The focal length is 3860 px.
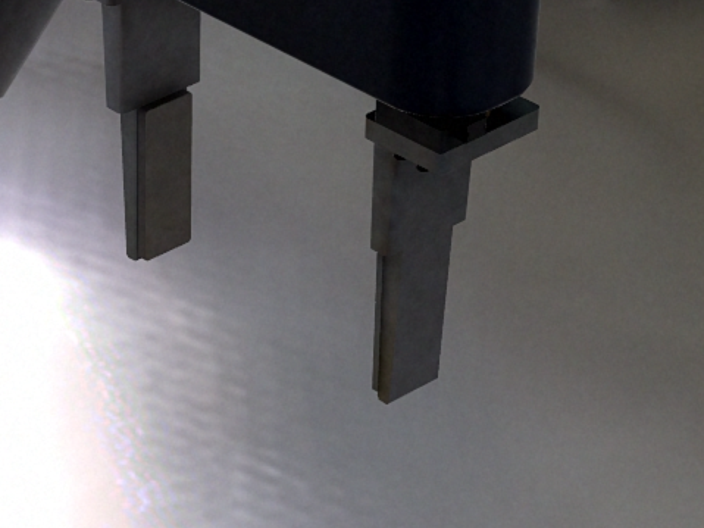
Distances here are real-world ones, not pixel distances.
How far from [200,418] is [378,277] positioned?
203 millimetres

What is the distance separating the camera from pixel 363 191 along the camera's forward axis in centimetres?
133.8

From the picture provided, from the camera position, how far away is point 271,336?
124.8 cm

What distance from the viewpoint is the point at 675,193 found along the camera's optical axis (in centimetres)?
135.1

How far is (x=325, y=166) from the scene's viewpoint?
1352mm

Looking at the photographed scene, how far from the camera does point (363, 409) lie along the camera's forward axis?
121.2 cm

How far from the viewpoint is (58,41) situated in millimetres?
1424

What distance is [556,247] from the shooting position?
51.64 inches

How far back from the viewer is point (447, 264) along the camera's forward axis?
101.6 centimetres

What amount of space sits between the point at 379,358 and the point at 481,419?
0.194 metres

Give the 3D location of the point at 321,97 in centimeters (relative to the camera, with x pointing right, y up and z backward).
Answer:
(-1.1, 6.0, -139.8)

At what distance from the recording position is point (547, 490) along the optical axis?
117.8cm

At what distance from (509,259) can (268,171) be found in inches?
3.88

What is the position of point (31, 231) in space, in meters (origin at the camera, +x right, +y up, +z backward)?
(-0.108, 0.011, -1.298)

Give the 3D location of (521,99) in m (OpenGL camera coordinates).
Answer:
(0.043, 0.042, -0.987)
